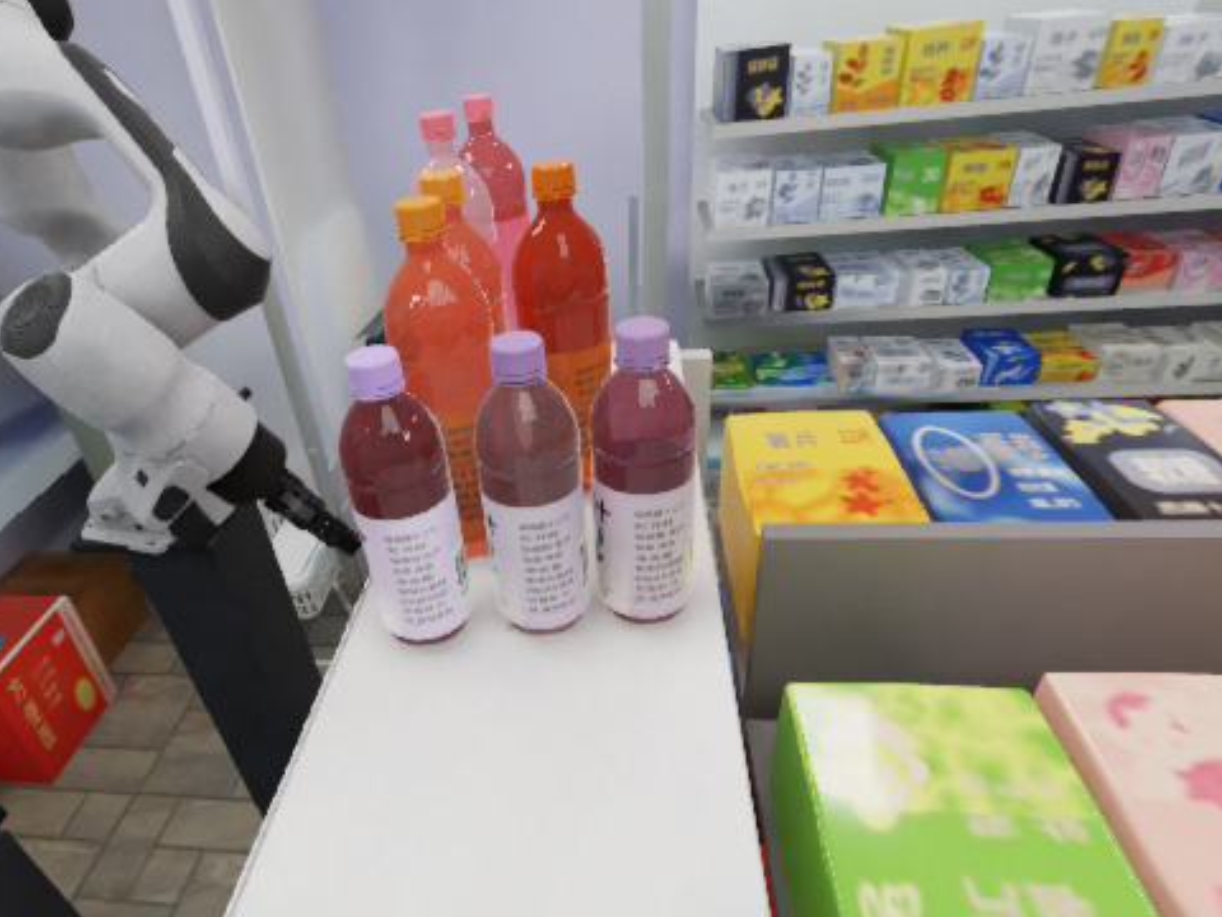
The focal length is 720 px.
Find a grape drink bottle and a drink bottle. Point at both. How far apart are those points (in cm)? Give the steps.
Grape drink bottle: at (413, 454), depth ≈ 41.3 cm
Drink bottle: at (647, 416), depth ≈ 40.2 cm
Difference in the image plane ≈ 13.3 cm
Depth difference = 41.3 − 40.2 = 1.1 cm
Distance = √(difference in the image plane² + depth difference²) = √(13.3² + 1.1²) = 13.3 cm
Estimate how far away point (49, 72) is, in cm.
57.2
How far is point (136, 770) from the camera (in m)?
2.243
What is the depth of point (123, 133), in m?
0.572
